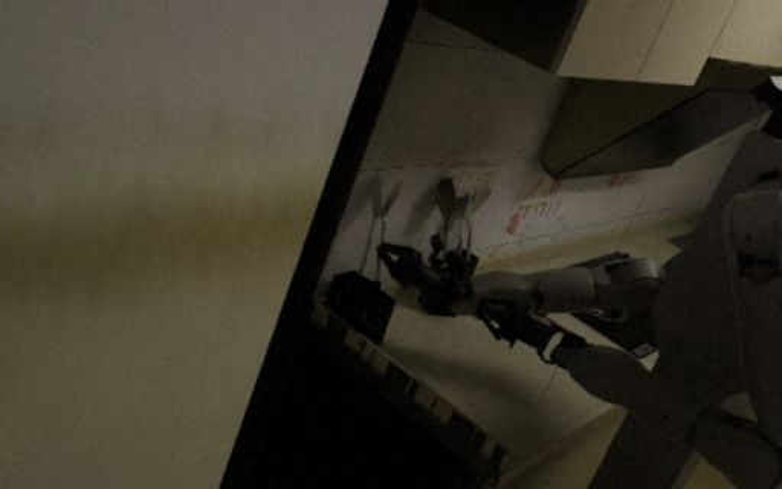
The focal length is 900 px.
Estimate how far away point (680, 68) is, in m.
2.14
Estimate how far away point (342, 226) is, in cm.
206.6
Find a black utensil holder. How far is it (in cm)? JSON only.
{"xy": [387, 312], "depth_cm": 208.7}
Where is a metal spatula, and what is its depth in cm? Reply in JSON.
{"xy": [445, 194], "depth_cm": 226.6}
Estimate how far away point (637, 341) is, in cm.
268.8
